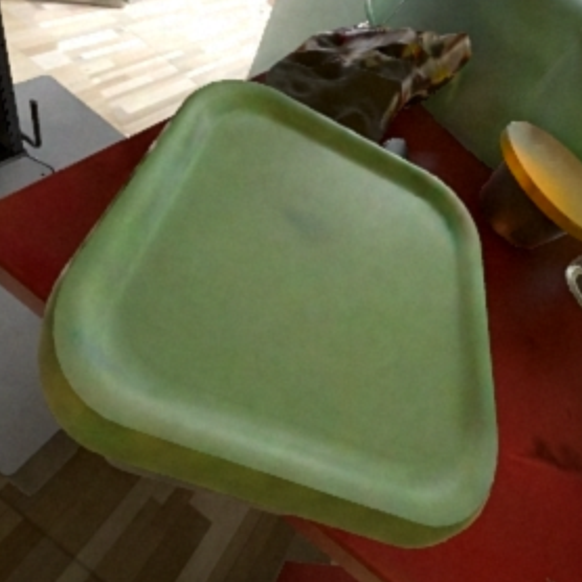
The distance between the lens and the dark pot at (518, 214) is 0.350 m.
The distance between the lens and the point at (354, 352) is 0.126 m.
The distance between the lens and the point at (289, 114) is 0.165 m.
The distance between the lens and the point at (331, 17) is 1.256 m.
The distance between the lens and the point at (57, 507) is 0.848 m.
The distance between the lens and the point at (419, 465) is 0.117 m.
